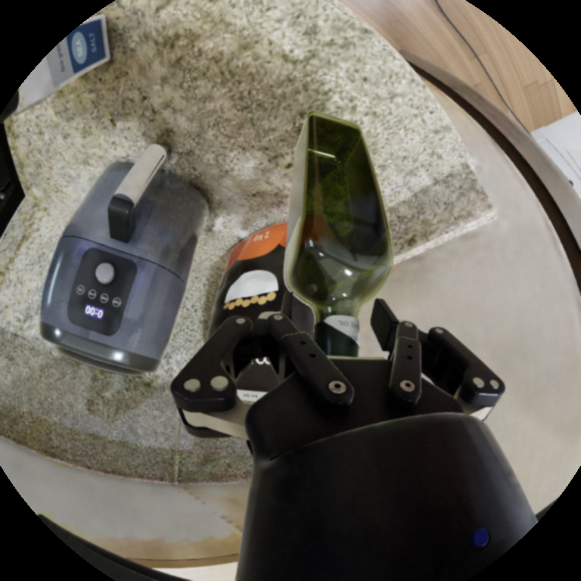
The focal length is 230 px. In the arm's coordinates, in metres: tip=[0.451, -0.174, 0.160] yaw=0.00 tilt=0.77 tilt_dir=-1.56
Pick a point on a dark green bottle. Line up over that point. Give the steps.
Dark green bottle: at (325, 175)
Going straight down, the gripper lands at: (325, 140)
Error right in the image ≈ -0.010 m
Error up in the image ≈ 0.042 m (as if seen from straight overhead; perspective puts the point's pixel below the landing spot)
Image right, in the arm's axes = (cos(yaw), sin(yaw)) = (cos(0.00), sin(0.00)) = (1.000, 0.000)
Image up, in the arm's axes = (-sin(yaw), cos(yaw)) = (0.000, 1.000)
Move = error right * image right + error up * image up = -0.010 * (1.000, 0.000) + 0.042 * (0.000, 1.000) = (-0.010, 0.042) m
New position = tip + move = (0.451, -0.174) + (-0.010, 0.042) = (0.441, -0.132) m
Distance to move = sqrt((-0.010)^2 + 0.042^2) = 0.043 m
Lined up already (within 0.02 m)? 0.043 >= 0.02, so no
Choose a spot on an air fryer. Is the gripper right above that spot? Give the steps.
Air fryer: at (100, 259)
Going straight down, the gripper lands at: (325, 140)
Error right in the image ≈ -0.277 m
Error up in the image ≈ -0.038 m
Image right, in the arm's axes = (cos(yaw), sin(yaw)) = (cos(0.00), sin(0.00)) = (1.000, 0.000)
Image up, in the arm's axes = (-sin(yaw), cos(yaw)) = (0.000, 1.000)
Move = error right * image right + error up * image up = -0.277 * (1.000, 0.000) + (-0.038) * (0.000, 1.000) = (-0.277, -0.038) m
New position = tip + move = (0.451, -0.174) + (-0.277, -0.038) = (0.174, -0.212) m
Distance to move = sqrt((-0.277)^2 + (-0.038)^2) = 0.280 m
Lined up (within 0.02 m)? 0.280 >= 0.02, so no
